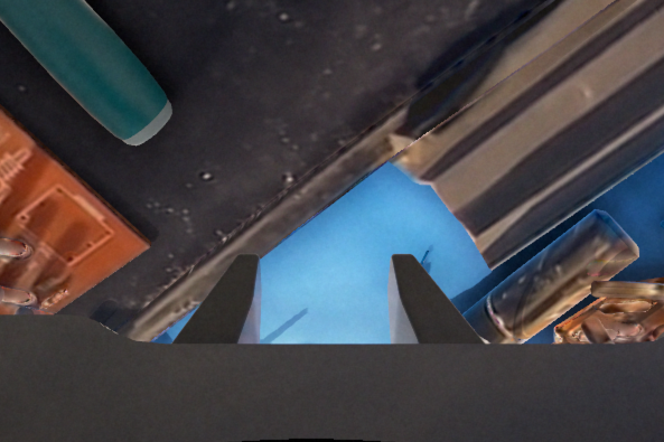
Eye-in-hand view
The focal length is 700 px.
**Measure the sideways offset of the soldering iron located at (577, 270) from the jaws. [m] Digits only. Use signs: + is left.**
-0.069

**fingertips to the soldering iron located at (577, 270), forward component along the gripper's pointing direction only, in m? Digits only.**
0.039

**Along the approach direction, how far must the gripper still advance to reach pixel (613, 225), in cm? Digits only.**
4.5

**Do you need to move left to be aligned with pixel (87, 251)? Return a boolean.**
true

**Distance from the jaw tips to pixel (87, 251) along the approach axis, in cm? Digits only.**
3.9

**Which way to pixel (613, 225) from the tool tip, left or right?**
right

